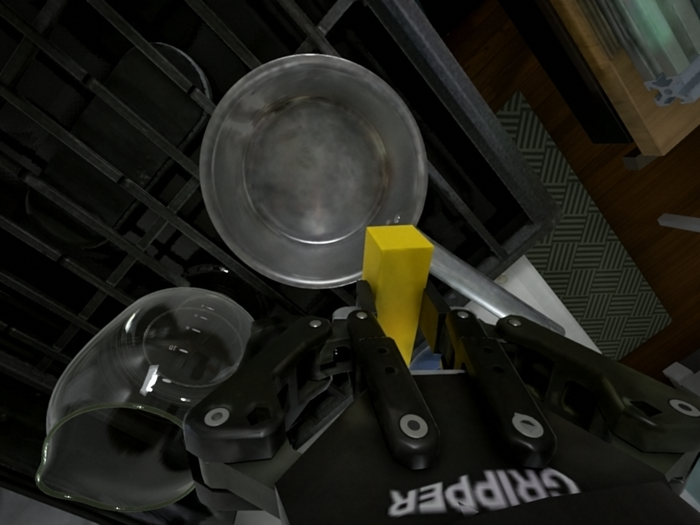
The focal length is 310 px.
How far should the hand move laterally to line up with the stovetop near 395,21? [centimetres] Return JSON. Count right as positive.
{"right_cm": 1.9}
In the image, to point at the stovetop near 395,21, up or down for the end effector? Return JSON.
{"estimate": "up"}
Project the fingertip-to-small open steel pot near 316,130 vector onto the approach axis: how long is it? [centimetres] Return JSON.
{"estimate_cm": 13.8}
With depth held fixed, what translation aligns the gripper with the small open steel pot near 316,130? [centimetres] Return JSON. Use signs: + is right and up.
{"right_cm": -4.8, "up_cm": 9.4}
how far forward along the tool axis is the stovetop near 395,21 relative to the finger tips
[centimetres] Return JSON.
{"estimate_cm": 14.9}
